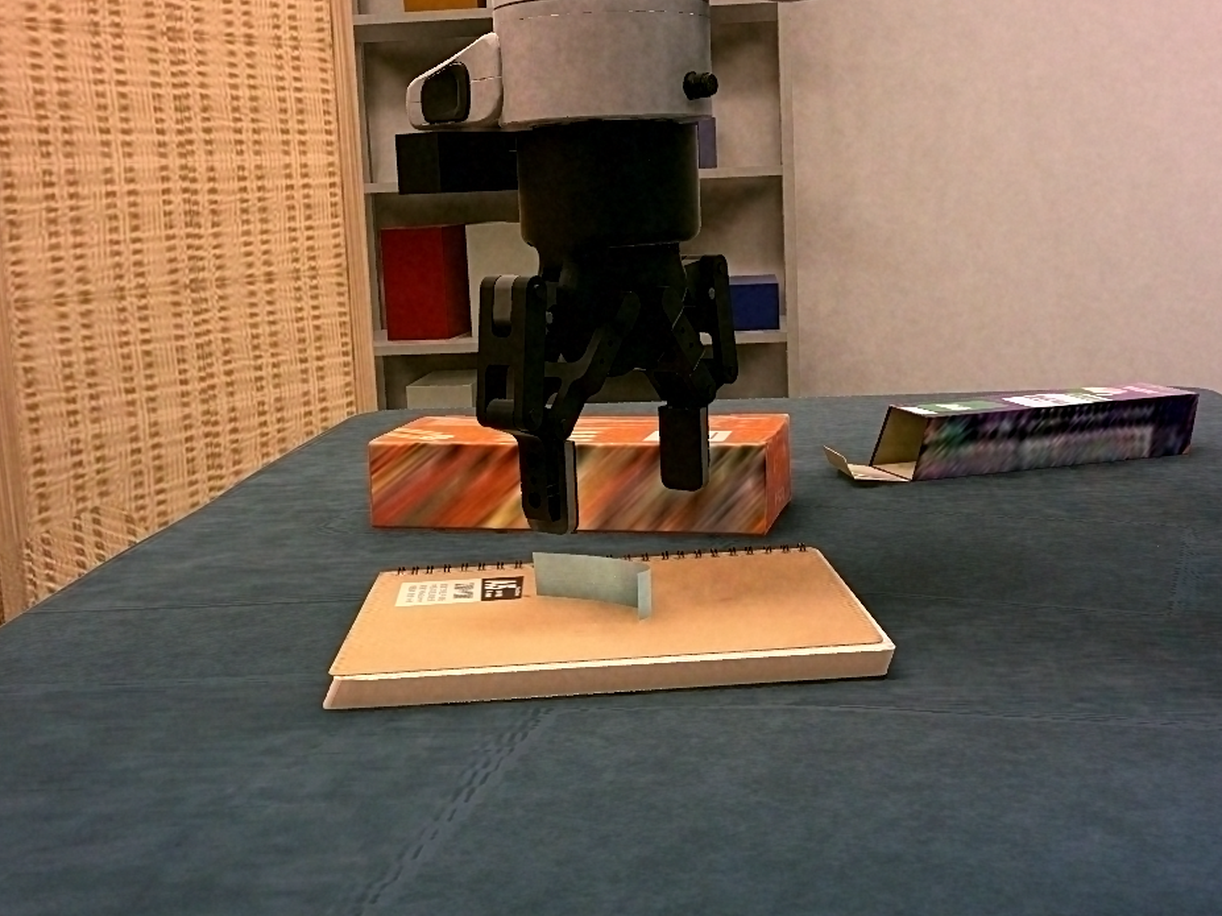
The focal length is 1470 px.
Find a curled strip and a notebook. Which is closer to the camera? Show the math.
Curled strip: at (633, 589), depth ≈ 61.7 cm
Notebook: at (417, 662), depth ≈ 55.9 cm
Compare the depths: 55.9 < 61.7
Closer to the camera: notebook
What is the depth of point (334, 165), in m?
1.649
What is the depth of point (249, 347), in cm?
155.3
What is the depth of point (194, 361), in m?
1.491
